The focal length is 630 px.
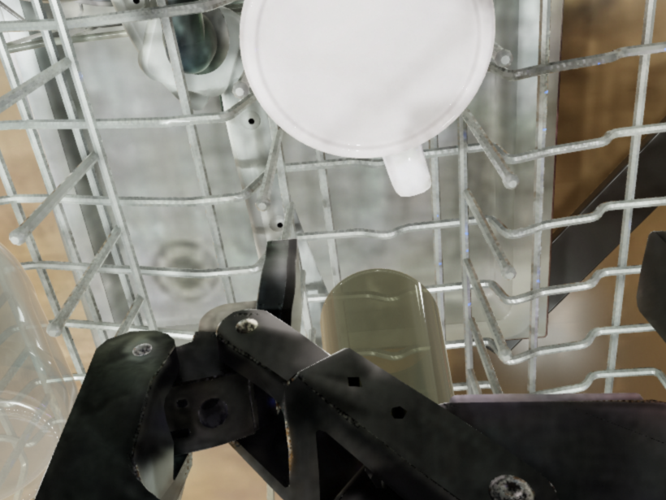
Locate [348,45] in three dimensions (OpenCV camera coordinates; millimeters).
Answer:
(5, -65, 202)

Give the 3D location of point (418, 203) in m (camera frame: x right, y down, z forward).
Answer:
(0.103, -0.056, 0.763)

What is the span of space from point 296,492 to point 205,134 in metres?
0.664

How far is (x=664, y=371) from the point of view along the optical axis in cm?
112.0

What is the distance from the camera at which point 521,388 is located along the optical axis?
114.0 cm

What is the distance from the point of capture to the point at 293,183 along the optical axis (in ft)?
2.477

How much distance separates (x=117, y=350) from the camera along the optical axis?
10.8 centimetres

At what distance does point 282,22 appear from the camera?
0.648 ft

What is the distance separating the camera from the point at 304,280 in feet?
1.145

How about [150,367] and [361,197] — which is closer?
[150,367]

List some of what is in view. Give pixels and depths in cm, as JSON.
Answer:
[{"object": "dishwasher rack", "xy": [184, 16], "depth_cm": 28.3}, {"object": "white mug", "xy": [310, 32], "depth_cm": 20.0}]

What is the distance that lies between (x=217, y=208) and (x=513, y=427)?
70.2cm

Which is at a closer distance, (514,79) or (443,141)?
(514,79)

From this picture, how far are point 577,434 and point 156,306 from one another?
0.789 metres

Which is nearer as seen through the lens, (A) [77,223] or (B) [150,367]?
(B) [150,367]

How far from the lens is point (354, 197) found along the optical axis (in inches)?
29.96

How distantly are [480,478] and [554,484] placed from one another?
0.014 metres

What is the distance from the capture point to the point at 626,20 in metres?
0.850
